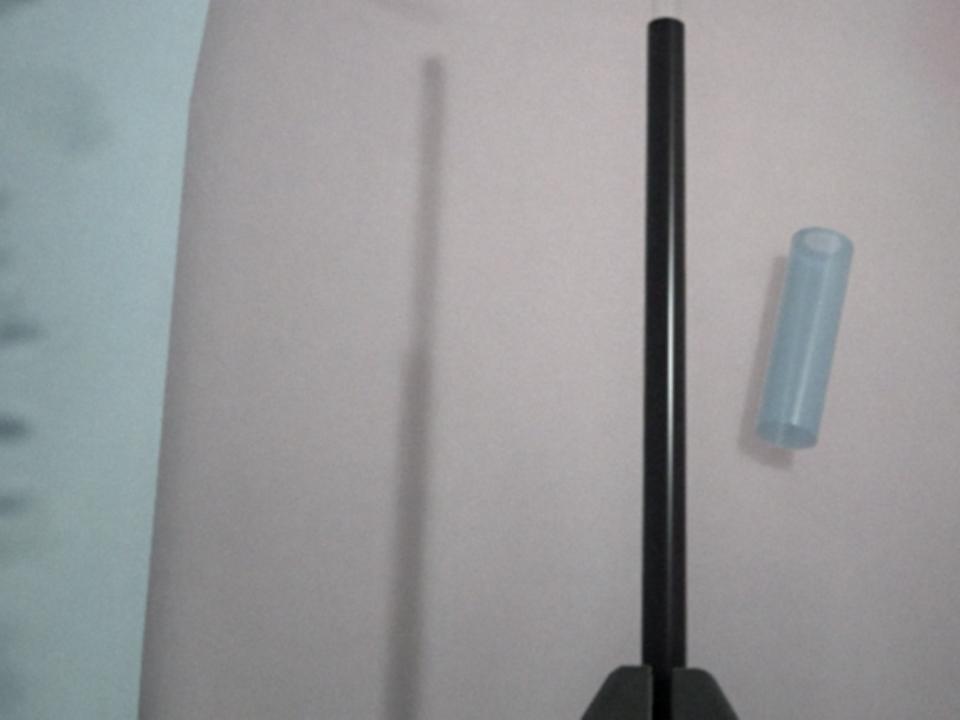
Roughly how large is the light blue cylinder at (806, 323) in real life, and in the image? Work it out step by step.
Physical size ≈ 3.5 cm
Edges: (783, 447), (825, 228)
Size in pixels = √((825 − 783)² + (447 − 228)²) = 223 px
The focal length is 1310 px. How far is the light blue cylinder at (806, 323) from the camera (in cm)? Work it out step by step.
Distance from the camera = focal length × physical size ÷ size in pixels = 1310 × 3.5 ÷ 223 = 20.6 cm
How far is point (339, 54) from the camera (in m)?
0.19
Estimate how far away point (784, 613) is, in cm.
18.5
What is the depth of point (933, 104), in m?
0.24
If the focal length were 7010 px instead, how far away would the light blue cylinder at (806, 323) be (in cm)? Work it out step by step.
Distance from the camera = focal length × physical size ÷ size in pixels = 7010 × 3.5 ÷ 223 = 110.0 cm
